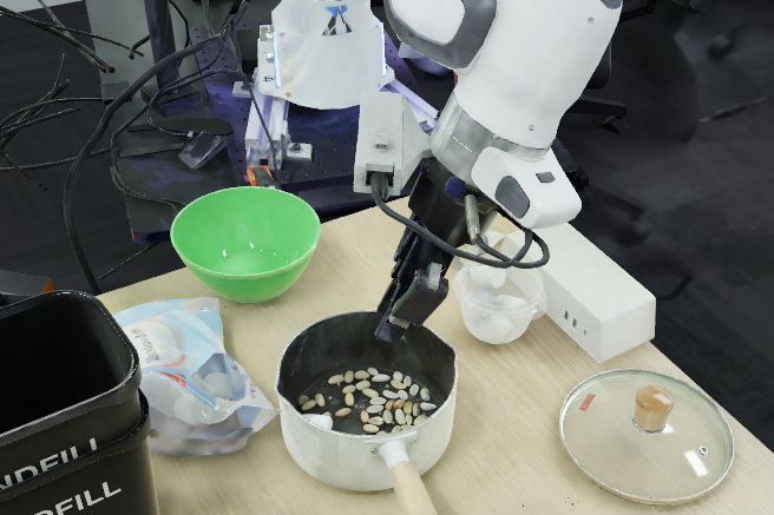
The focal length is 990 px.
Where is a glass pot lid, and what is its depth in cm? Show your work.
Position in the image: (662, 426)
Edge pixels: (560, 408), (731, 465)
Apparent size = √((731 - 560)² + (465 - 408)²) = 180 px
Actual size ≈ 16.9 cm
Depth = focal length · actual size / apparent size = 990 · 16.9 / 180 = 93.0 cm
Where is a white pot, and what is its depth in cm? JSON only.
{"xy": [323, 459], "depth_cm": 86.7}
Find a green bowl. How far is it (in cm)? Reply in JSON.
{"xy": [238, 246], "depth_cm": 112.6}
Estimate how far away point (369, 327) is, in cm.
96.6
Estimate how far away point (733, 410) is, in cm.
203.2
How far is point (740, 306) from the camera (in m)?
2.278
